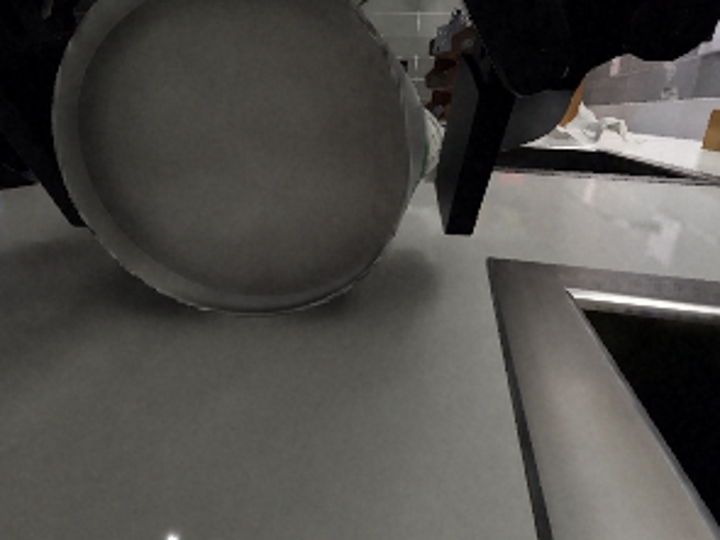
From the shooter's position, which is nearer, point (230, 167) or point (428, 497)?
point (428, 497)

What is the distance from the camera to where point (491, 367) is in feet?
0.205

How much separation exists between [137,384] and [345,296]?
40 millimetres

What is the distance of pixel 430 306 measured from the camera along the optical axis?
3.18 inches

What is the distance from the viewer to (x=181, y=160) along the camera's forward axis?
0.071m

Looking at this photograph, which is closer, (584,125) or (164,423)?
(164,423)

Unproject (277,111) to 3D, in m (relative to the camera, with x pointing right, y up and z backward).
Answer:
(-0.015, 0.030, -0.068)

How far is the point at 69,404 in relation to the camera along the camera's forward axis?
56 millimetres

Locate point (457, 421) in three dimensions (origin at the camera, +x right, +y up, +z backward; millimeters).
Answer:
(14, -19, -53)

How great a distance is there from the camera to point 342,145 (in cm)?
6.9

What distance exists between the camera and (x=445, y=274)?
0.096 metres

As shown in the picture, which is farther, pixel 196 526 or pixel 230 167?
pixel 230 167

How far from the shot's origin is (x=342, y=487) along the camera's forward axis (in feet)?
0.146

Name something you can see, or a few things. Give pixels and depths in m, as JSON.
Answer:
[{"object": "white crumpled napkin", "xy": [584, 118], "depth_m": 0.616}, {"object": "cup", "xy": [311, 147], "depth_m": 0.070}]

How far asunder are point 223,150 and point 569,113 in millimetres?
1364

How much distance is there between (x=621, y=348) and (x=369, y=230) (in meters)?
0.065

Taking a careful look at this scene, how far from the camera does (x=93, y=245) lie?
0.112m
